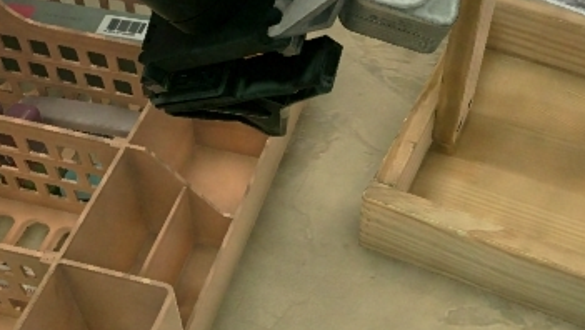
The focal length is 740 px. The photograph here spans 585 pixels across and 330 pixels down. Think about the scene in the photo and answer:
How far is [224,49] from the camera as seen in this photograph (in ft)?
1.031

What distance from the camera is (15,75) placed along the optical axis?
545mm

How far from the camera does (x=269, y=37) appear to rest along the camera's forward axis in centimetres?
30.3

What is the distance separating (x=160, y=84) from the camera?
34.7 cm

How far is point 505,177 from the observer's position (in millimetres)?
515

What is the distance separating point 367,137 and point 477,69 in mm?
97

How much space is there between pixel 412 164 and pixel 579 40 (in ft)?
0.599

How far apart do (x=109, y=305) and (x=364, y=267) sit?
0.535 ft

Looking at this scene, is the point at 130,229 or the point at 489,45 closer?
the point at 130,229

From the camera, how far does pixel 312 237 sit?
0.494 metres

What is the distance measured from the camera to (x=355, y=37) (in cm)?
62.6

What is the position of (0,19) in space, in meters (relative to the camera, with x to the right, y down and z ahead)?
(-0.187, -0.093, 0.504)

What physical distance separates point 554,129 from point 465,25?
0.501ft

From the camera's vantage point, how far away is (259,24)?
30.2 cm

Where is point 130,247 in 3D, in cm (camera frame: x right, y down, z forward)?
(-10.0, 5.2, 47.0)

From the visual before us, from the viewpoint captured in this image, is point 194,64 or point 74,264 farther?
point 74,264

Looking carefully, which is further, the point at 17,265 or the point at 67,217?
the point at 67,217
